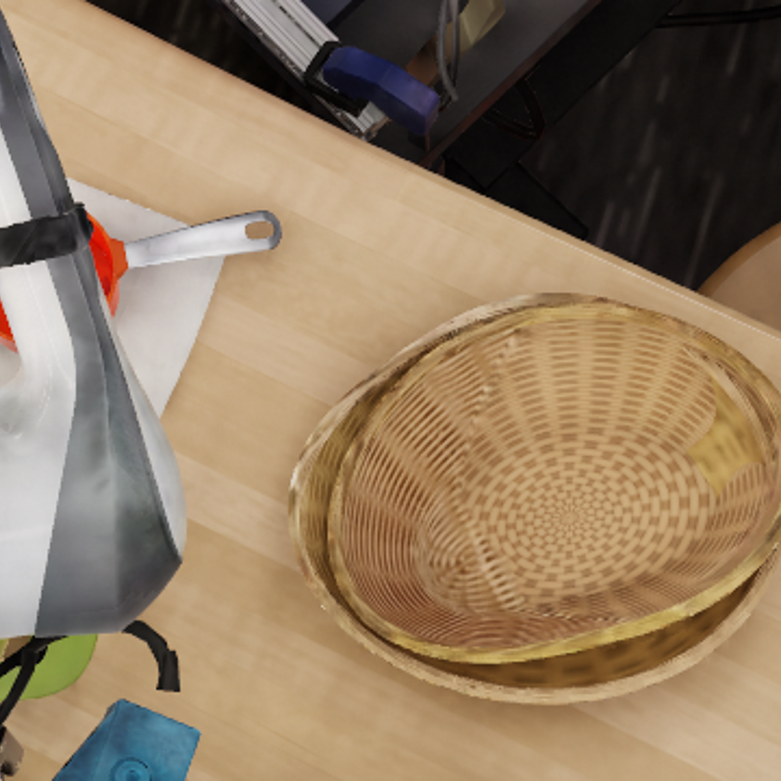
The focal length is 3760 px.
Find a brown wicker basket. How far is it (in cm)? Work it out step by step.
Location: (528, 413)
Endpoints: (518, 312), (601, 646)
Size in the image = √((601 - 518)² + (646 - 312)²) = 344 px
Physical size ≈ 16.4 cm
Distance = focal length × physical size / size in the image = 3760 × 16.4 / 344 = 179.3 cm
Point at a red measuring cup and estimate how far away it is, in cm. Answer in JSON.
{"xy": [148, 252], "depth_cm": 179.3}
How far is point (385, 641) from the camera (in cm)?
173.3
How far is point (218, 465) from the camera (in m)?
1.805
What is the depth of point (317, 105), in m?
2.060
